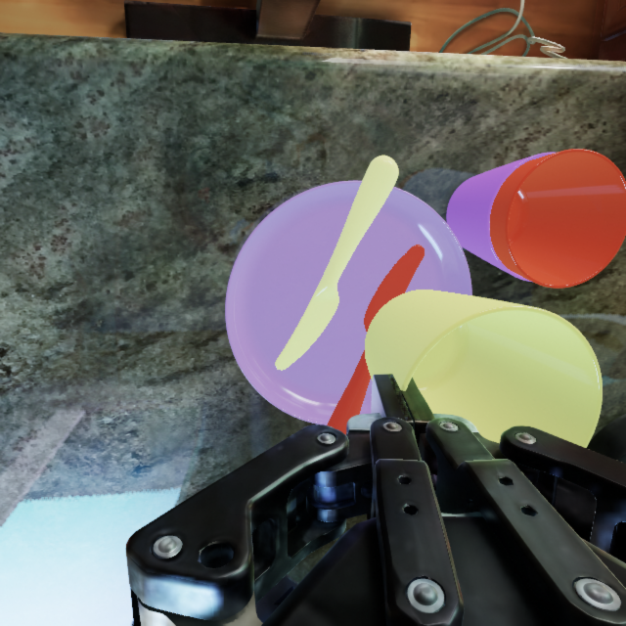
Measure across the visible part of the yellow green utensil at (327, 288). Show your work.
True span ≈ 16.5 cm
Edge pixels: (293, 362), (390, 157)
Span in the image = sqrt((390 - 293)^2 + (362 - 157)^2) = 227 px
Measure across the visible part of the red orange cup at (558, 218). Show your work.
True span ≈ 7.7 cm
Edge pixels: (558, 151), (558, 288)
Span in the image = 288 - 151 = 137 px
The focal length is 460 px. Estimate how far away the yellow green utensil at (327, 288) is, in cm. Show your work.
Distance from the camera = focal length * true span / span in the image = 460 * 16.5 / 227 = 33.4 cm
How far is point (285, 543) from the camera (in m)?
0.106
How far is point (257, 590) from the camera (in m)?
0.101
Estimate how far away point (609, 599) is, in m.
0.068
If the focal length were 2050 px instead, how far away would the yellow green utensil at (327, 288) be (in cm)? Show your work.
Distance from the camera = focal length * true span / span in the image = 2050 * 16.5 / 227 = 149.0 cm
